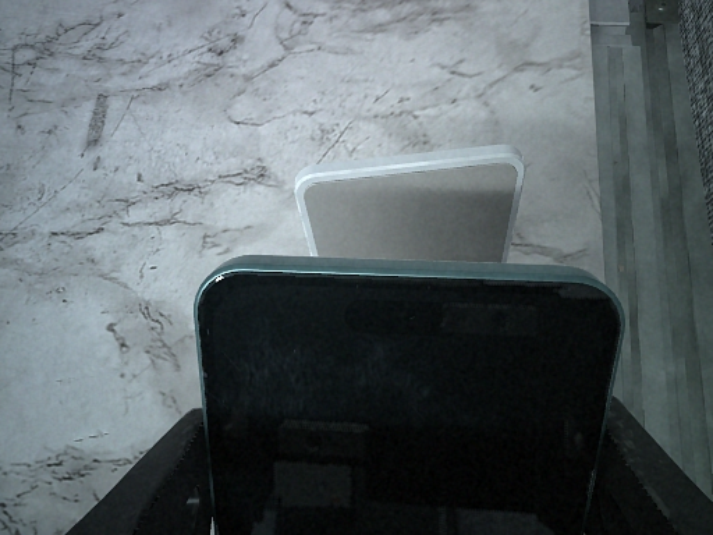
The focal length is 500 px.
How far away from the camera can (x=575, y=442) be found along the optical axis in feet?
0.278

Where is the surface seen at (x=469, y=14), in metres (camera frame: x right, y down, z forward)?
(0.071, -0.158, 0.311)

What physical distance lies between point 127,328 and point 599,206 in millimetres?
246

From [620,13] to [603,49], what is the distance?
3.2 centimetres

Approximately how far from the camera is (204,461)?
0.307 feet

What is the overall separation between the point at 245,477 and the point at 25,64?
353 mm

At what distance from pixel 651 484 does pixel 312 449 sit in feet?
0.176

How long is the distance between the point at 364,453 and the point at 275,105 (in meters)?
0.250

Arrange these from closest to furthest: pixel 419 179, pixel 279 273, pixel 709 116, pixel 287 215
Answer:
pixel 279 273, pixel 419 179, pixel 287 215, pixel 709 116

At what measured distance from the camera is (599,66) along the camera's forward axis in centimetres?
30.2

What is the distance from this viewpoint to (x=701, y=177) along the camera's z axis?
11.70 inches

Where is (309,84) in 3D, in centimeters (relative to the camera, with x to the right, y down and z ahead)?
(-2.8, -11.1, 30.0)

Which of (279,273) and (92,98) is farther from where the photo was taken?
(92,98)

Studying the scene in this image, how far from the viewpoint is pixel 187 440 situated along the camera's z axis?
0.087 metres

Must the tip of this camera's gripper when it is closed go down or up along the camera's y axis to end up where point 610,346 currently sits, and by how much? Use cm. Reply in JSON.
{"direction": "up", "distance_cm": 2.0}

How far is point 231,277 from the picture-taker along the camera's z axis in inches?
3.13

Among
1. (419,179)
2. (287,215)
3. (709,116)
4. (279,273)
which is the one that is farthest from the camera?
(709,116)

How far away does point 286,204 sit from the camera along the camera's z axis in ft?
0.884

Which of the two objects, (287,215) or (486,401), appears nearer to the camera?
(486,401)

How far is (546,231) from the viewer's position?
25.0 centimetres

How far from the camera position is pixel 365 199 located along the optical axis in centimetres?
14.1

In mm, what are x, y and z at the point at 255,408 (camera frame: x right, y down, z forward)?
(-18, 25, 87)

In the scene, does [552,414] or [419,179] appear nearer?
[552,414]

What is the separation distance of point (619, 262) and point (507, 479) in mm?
212

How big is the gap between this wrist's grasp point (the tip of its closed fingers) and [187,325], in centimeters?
17.3

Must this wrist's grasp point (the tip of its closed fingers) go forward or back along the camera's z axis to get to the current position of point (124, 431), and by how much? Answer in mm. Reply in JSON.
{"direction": "forward", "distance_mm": 129}

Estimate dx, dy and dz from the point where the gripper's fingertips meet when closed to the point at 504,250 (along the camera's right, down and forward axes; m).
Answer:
(0.040, -0.038, 0.059)
